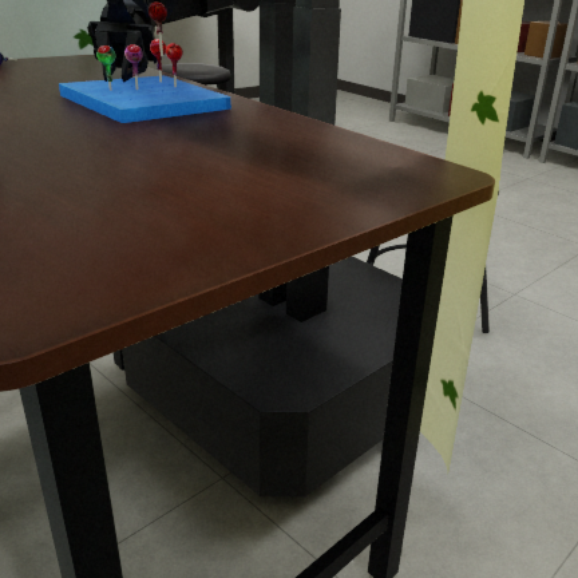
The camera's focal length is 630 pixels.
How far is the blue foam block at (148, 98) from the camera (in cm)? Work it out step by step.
Physical span: about 20.7 cm
Endpoints: (77, 104), (219, 93)
Span in the image = sqrt((219 - 77)^2 + (104 - 93)^2) = 142 px
Distance = focal length * physical span / span in the image = 630 * 20.7 / 142 = 91.8 cm
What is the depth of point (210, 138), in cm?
82.0
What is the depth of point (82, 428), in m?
0.48
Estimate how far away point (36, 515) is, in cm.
117.3
